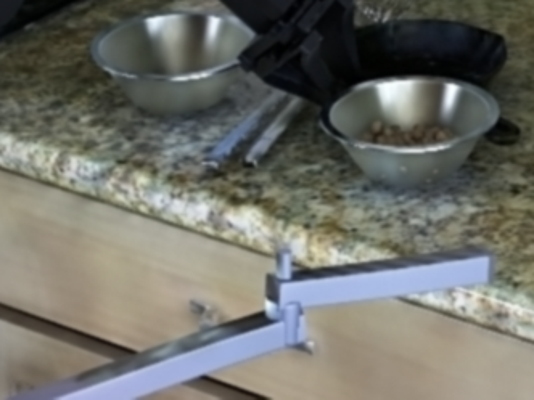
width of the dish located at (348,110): 0.13 m
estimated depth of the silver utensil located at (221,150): 2.77 m
